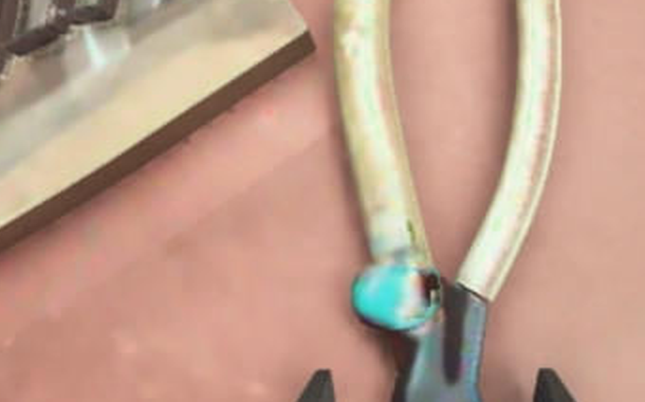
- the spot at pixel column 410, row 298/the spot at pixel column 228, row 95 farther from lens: The spot at pixel column 228, row 95
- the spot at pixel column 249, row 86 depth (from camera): 14 cm
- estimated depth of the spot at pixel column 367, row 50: 13 cm
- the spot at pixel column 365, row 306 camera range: 12 cm
